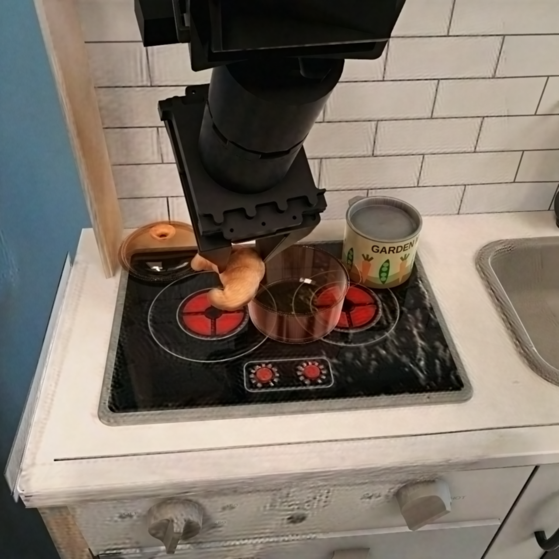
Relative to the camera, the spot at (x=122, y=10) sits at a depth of 45.3 centimetres.
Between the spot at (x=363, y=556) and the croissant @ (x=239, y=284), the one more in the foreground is the croissant @ (x=239, y=284).
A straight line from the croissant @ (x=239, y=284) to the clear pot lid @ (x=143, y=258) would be 14.7 centimetres long.
